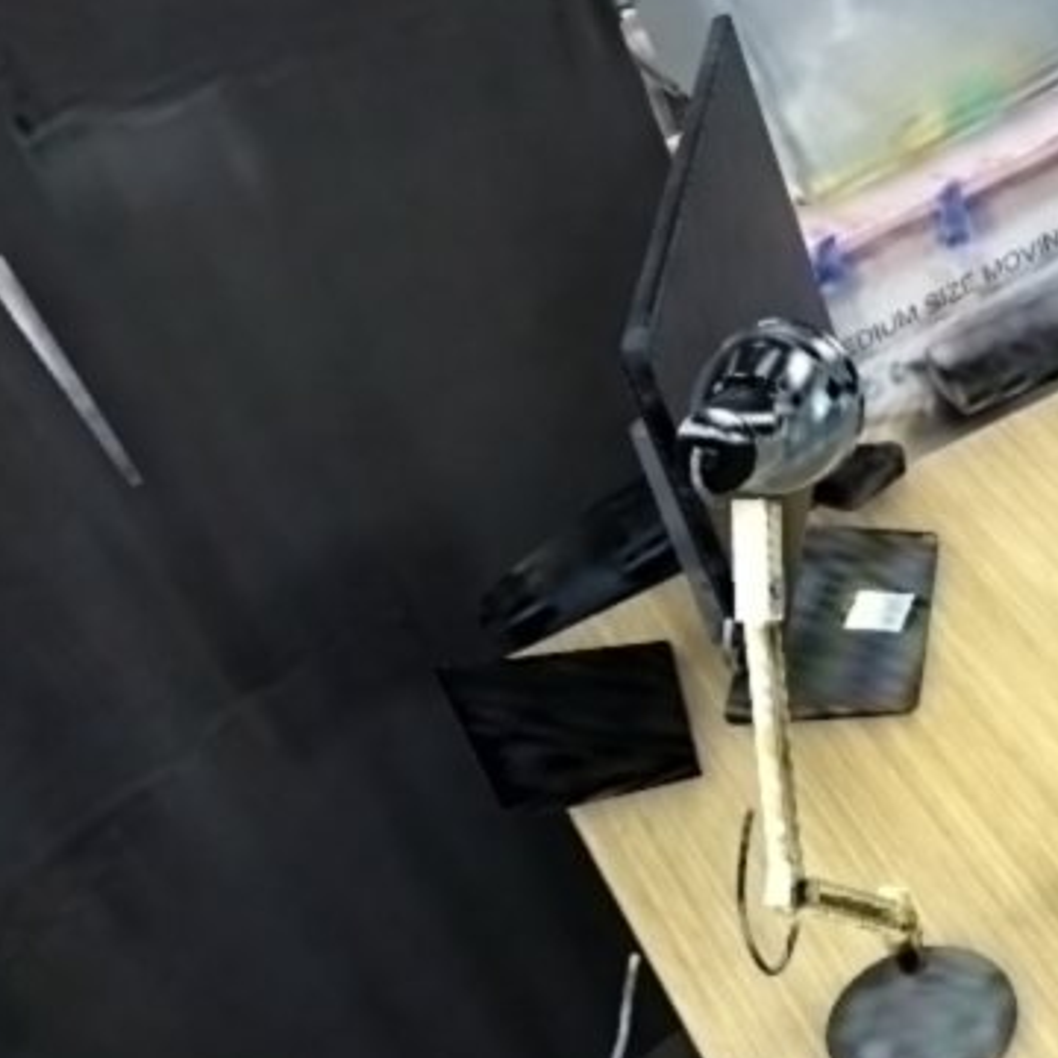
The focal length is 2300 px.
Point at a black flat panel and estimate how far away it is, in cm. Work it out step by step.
Location: (642, 736)
Edge pixels: (470, 744), (684, 695)
Size in pixels = sqrt((684 - 470)^2 + (744 - 695)^2) = 220 px
Actual size ≈ 20.2 cm
Depth = focal length * actual size / size in pixels = 2300 * 20.2 / 220 = 211.2 cm
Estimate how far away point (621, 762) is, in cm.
199.9
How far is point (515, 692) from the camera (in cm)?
210.4
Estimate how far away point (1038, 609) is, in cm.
203.3
